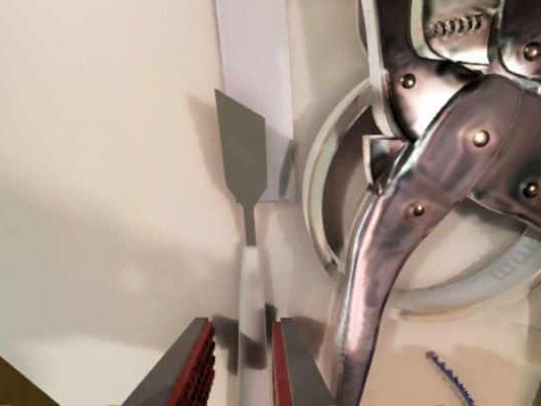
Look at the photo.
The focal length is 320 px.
distance from camera to the small serrated strip near (461, 392)?
Roughly 13.6 centimeters from the viewpoint.
Let me know whether the tape roll near (509, 273) is farther from the camera than 6 centimeters. Write 1 for yes and 0 for no.
1
what depth is the spot at (437, 65) at
That's 7.7 centimeters.
Tell me how far it is between the craft scraper near (247, 171) and the spot at (422, 9).
Approximately 6.0 centimeters.
what is distance of the spot at (410, 277) to the camera
About 12.2 centimeters from the camera.
Please compute the straight-line distance between the tape roll near (509, 273) and the small serrated strip near (461, 392).
It comes to 6.0 centimeters.
